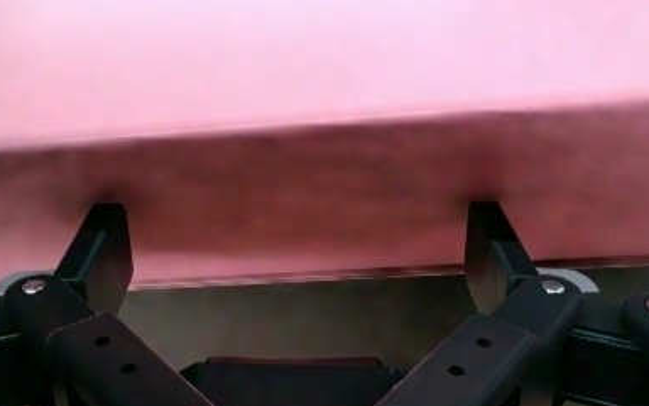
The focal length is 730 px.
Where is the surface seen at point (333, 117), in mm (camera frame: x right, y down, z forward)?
(2, -17, 143)

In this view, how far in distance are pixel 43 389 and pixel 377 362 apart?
0.212 feet

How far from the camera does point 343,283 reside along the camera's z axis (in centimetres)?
27.0

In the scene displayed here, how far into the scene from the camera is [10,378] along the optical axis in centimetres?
13.6

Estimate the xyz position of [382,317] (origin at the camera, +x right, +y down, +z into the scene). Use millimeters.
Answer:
(21, 41, 265)

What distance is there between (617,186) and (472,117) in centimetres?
5.3

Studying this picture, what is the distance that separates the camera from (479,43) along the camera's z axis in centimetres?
14.3

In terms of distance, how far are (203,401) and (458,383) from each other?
0.121 ft

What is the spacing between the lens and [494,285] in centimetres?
15.9

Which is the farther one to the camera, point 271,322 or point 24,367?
point 271,322

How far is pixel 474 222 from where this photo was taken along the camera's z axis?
17.7 cm

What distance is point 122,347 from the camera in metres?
0.12

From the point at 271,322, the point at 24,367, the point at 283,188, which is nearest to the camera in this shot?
the point at 24,367

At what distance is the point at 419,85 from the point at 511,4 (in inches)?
0.98

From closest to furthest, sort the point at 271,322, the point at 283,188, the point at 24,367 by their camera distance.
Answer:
the point at 24,367 < the point at 283,188 < the point at 271,322

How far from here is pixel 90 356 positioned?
0.11 metres

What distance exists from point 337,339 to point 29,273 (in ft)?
0.44

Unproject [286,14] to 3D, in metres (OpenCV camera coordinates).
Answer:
(-0.008, -0.039, 0.150)

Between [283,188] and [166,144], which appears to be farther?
[283,188]

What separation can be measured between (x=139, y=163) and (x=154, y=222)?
0.04 metres

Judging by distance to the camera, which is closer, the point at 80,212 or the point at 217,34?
the point at 217,34

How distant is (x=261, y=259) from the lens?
222 mm

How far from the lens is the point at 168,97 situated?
14.8 centimetres
